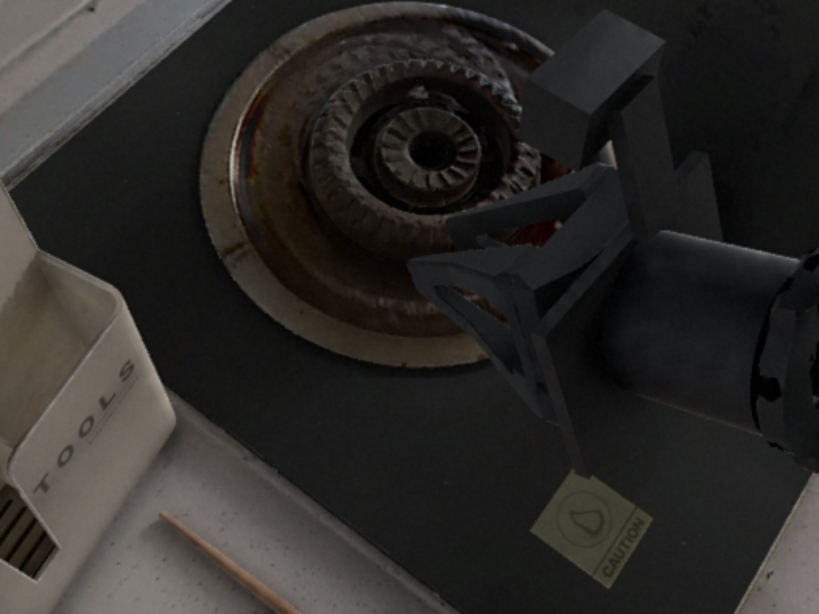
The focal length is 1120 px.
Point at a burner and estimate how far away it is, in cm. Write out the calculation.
Location: (360, 225)
Edges: (335, 224), (499, 86)
Span in pixels = √((499 − 335)² + (224 − 86)²) = 214 px
Actual span ≈ 11.6 cm
Distance = focal length × actual span ÷ span in pixels = 1120 × 11.6 ÷ 214 = 60.7 cm
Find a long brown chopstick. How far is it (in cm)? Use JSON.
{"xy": [214, 555], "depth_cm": 49.3}
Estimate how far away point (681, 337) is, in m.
0.347
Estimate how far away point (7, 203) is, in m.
0.392
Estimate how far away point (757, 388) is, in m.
0.339
